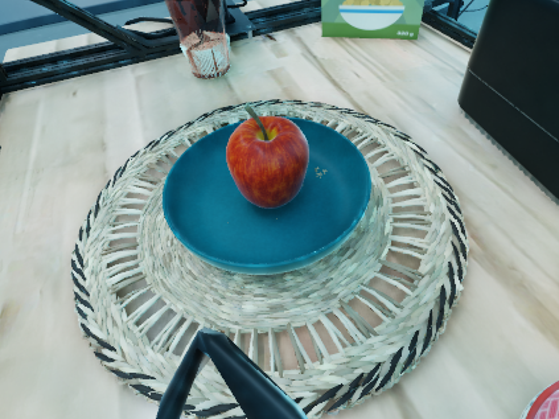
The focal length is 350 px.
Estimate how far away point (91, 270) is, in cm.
31.7
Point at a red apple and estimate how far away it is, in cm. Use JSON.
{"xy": [257, 152], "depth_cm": 28.8}
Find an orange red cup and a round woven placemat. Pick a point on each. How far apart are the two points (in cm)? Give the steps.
Orange red cup: pixel (196, 29), depth ≈ 49.5 cm
Round woven placemat: pixel (333, 282), depth ≈ 29.8 cm
Offset across the image ≈ 34.3 cm
Depth offset = 49.5 - 29.8 = 19.7 cm
Total distance = √(offset across the image² + depth offset²) = √(34.3² + 19.7²) = 39.6 cm
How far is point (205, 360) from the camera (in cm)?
7.3
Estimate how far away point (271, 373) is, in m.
0.250
